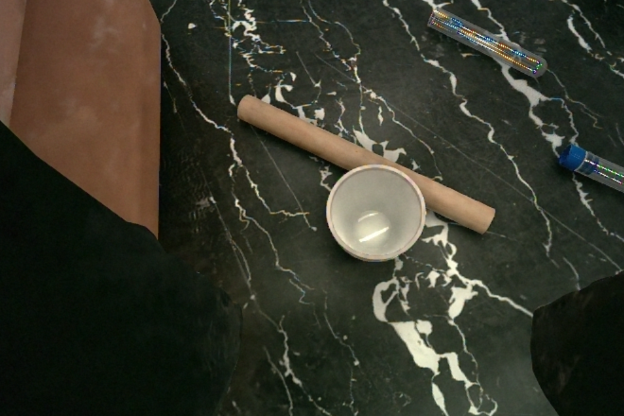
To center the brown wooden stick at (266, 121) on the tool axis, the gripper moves 5.3 centimeters to the left and 2.0 centimeters up.
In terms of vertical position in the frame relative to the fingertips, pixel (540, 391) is further down.
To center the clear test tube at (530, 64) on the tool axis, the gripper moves 10.0 centimeters to the right and 5.0 centimeters up.
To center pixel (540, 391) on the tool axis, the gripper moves 8.6 centimeters to the right and 10.2 centimeters down.
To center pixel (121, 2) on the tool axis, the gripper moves 10.6 centimeters to the left and 7.5 centimeters up.
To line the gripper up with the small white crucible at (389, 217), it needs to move 1.5 centimeters to the right.
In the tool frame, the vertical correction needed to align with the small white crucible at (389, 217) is 2.9 centimeters down.
